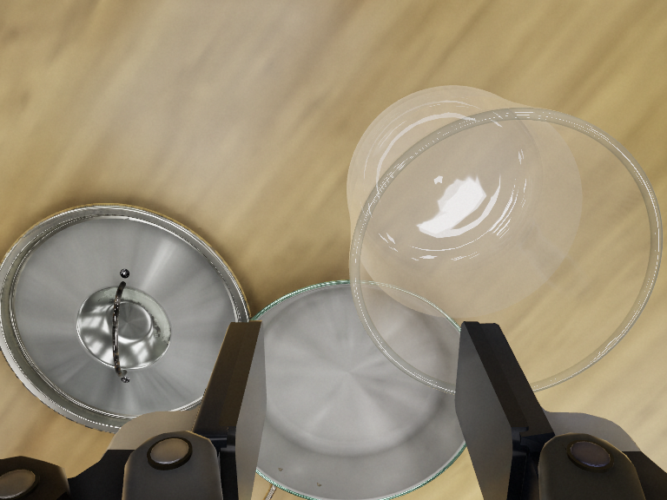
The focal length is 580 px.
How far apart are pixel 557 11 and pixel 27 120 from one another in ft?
0.73

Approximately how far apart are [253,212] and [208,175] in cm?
2.5

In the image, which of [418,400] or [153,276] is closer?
[153,276]

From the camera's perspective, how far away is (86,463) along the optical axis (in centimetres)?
30.8

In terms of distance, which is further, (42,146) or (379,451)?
(379,451)

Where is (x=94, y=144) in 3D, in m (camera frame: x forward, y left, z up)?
(0.248, 0.103, 0.045)

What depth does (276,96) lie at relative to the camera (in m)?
0.24

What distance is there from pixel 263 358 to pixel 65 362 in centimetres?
20.0

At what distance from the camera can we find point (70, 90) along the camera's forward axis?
0.24m

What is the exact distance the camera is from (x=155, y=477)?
7.3cm

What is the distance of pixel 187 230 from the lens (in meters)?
0.25

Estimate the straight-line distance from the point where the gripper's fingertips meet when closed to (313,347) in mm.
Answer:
160

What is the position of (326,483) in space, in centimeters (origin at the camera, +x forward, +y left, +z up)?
(29.0, 0.4, -11.7)

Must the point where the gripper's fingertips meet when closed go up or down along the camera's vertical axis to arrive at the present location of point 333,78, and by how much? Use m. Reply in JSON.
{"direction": "up", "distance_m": 0.095}

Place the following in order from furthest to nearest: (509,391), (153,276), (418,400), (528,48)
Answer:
(418,400)
(153,276)
(528,48)
(509,391)

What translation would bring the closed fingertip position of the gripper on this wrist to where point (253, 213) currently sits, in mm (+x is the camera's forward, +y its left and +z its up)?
(135, 42, 40)

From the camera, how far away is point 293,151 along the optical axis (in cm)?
25.0

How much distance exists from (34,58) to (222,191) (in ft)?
0.30

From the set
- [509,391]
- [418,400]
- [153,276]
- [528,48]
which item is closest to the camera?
[509,391]

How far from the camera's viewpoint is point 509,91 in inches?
9.50

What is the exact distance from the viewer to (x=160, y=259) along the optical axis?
0.859 feet

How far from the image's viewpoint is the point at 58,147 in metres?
0.25

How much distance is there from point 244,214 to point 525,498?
0.20m

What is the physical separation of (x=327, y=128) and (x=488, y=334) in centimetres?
15.4

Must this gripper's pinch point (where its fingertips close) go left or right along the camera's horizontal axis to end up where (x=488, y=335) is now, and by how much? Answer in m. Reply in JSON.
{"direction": "right", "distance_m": 0.024}

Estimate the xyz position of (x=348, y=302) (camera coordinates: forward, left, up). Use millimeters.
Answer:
(274, -7, -25)
